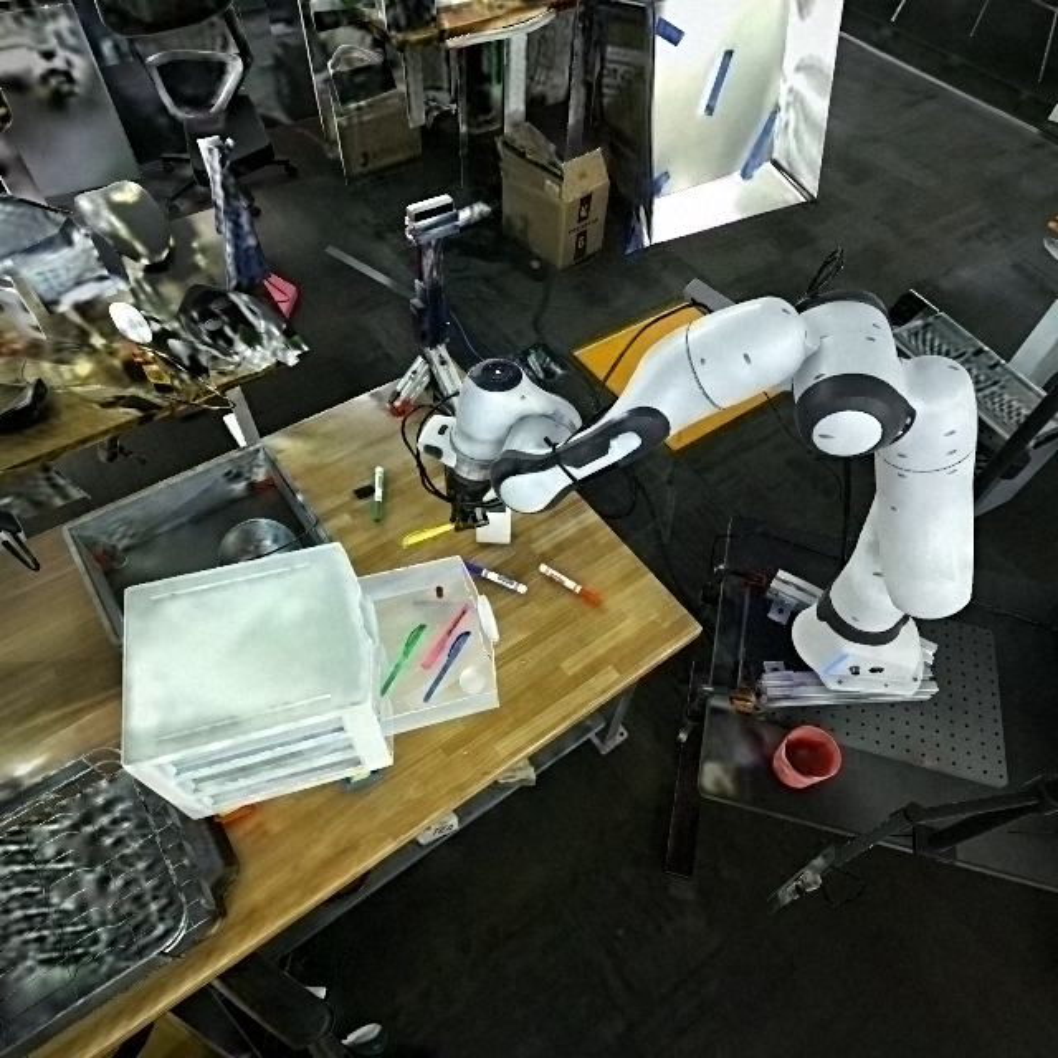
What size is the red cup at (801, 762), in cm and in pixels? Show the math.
Real size: about 11.0 cm
Opposite edges: (783, 781), (829, 735)
Size in the image = sqrt((829 - 783)^2 + (781 - 735)^2) = 65 px
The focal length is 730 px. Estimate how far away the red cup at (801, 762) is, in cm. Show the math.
Distance = focal length * real size / size in the image = 730 * 11.0 / 65 = 123.5 cm
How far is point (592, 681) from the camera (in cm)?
132.1
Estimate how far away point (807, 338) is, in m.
0.80
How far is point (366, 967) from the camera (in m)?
1.70
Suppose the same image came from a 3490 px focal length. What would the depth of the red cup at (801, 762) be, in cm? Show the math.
Distance = focal length * real size / size in the image = 3490 * 11.0 / 65 = 590.6 cm
